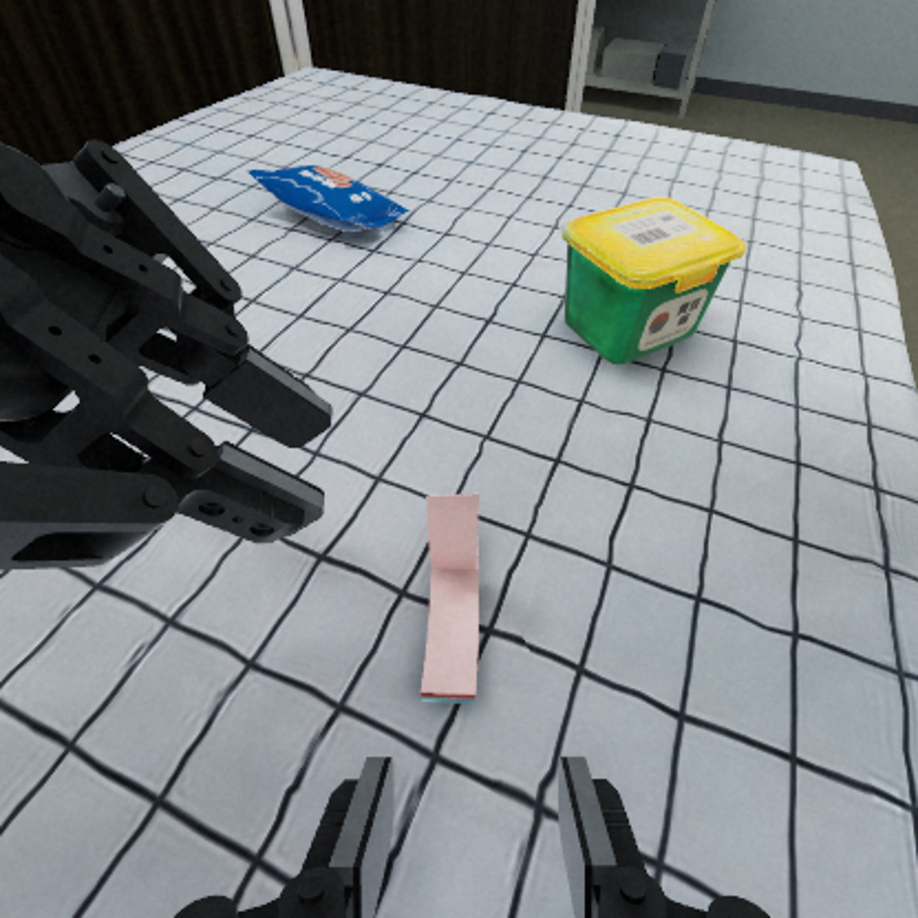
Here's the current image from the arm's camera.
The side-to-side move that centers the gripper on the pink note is twelve millimetres to the left.
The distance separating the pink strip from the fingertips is seventy millimetres.
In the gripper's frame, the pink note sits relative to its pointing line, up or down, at forty-nine millimetres up.
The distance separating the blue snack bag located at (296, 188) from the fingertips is four hundred sixteen millimetres.
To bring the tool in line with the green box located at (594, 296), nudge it right.
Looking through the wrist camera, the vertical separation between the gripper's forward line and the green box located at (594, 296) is one hundred sixty millimetres up.
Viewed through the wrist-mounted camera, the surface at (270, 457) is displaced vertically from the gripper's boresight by seventy-three millimetres up.
